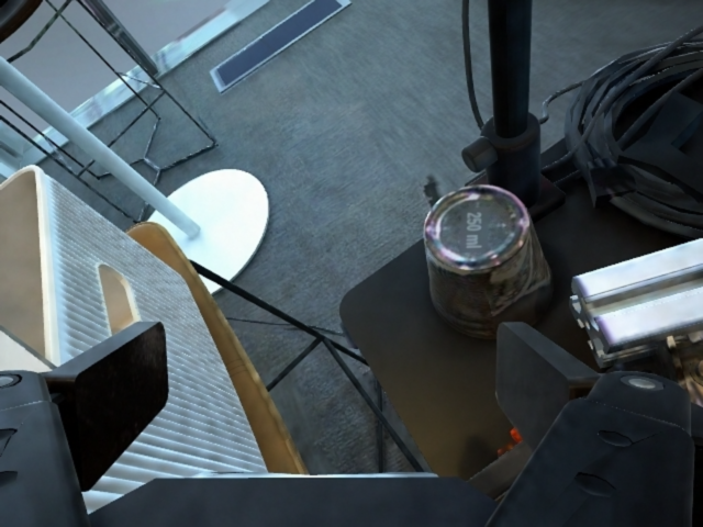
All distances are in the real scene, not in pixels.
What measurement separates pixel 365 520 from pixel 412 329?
0.832ft

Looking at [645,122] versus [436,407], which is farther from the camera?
[645,122]

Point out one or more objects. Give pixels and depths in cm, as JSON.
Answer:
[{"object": "cord", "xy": [677, 42], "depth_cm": 29.7}, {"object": "tapered cylindrical container", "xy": [487, 282], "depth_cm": 22.1}, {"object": "round table", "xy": [218, 223], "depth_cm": 155.1}]

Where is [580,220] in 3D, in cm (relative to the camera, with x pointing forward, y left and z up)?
(28.4, -15.3, 2.9)

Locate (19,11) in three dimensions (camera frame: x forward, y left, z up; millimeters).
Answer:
(1250, 978, 742)

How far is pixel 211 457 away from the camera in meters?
0.23

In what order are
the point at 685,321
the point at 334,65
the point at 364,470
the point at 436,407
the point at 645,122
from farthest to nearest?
the point at 334,65, the point at 364,470, the point at 645,122, the point at 436,407, the point at 685,321

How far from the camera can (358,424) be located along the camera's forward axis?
101.9 centimetres

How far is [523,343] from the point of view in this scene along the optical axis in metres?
0.09

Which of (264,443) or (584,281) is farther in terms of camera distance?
(264,443)

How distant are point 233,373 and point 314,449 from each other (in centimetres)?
75.3

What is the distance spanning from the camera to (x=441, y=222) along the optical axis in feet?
0.77

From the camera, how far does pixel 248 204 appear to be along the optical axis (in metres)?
1.54

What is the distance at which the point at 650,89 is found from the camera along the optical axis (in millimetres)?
303

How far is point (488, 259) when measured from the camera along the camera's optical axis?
213 mm

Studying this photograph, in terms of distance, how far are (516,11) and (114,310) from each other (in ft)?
1.30

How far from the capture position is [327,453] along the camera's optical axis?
1011mm

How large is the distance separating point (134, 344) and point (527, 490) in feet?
0.28
